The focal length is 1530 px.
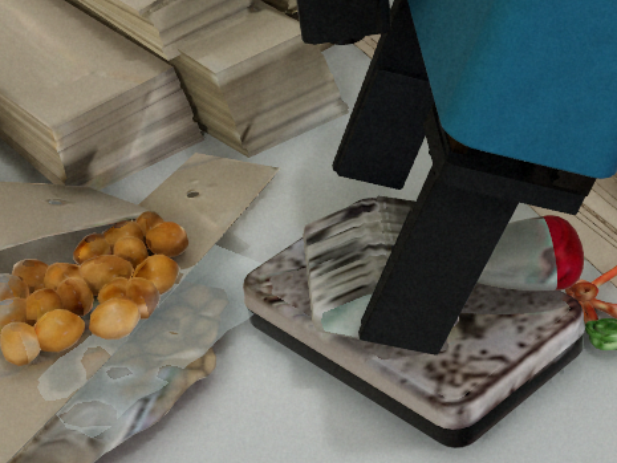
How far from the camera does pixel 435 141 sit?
14.74 inches

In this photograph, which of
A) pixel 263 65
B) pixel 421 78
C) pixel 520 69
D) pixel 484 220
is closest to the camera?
pixel 520 69

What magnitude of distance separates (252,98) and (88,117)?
6.0cm

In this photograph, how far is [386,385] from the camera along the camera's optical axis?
44.9cm

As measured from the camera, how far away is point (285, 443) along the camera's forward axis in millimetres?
453

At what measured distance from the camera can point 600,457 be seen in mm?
434

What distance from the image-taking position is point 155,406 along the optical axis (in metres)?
0.458

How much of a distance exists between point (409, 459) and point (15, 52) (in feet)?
0.811

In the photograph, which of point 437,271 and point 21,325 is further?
point 21,325

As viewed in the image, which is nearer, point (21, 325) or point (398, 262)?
point (398, 262)

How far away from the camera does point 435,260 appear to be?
40.7 centimetres

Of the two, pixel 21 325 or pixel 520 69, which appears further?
pixel 21 325

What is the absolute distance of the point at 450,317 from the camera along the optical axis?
42.1 centimetres

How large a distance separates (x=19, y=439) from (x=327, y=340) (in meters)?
0.094

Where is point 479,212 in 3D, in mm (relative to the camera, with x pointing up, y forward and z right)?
(5, 397, 44)

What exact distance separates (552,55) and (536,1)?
14 millimetres

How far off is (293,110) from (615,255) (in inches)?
5.50

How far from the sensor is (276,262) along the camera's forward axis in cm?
49.5

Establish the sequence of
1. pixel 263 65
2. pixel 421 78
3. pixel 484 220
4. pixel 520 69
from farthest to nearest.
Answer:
pixel 263 65 > pixel 421 78 > pixel 484 220 > pixel 520 69

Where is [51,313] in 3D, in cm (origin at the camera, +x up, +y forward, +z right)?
(-2.6, 48.1, -8.0)

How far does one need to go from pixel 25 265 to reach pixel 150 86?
9.5 centimetres

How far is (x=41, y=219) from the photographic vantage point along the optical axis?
1.717 ft

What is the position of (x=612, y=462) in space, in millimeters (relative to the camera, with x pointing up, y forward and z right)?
(-65, 432, 86)
